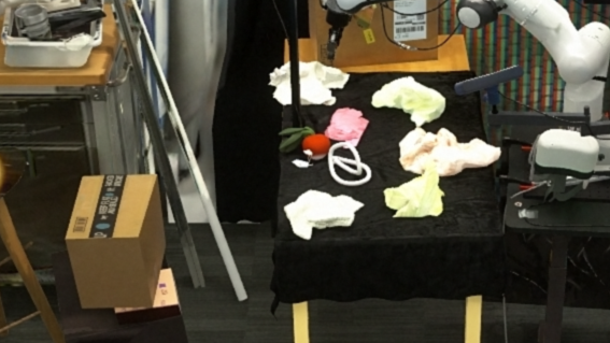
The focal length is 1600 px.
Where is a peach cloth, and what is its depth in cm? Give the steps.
Pixel: (448, 153)
Edges: (400, 152), (501, 152)
Span in pixels = 501 - 400 = 101 px
Physical span ≈ 28.8 cm
Depth = focal length * physical span / span in pixels = 1600 * 28.8 / 101 = 456.2 cm
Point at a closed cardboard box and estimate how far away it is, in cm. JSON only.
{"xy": [129, 220], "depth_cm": 452.9}
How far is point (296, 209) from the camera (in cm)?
433.7
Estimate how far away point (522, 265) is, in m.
5.715
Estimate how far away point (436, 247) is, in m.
4.291
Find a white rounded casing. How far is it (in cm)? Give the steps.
Pixel: (575, 160)
Edges: (532, 162), (593, 171)
Span in pixels = sqrt((593 - 532)^2 + (171 - 162)^2) = 62 px
Physical span ≈ 17.0 cm
Depth = focal length * physical span / span in pixels = 1600 * 17.0 / 62 = 438.7 cm
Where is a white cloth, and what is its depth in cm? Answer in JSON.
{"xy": [297, 212], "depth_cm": 433.0}
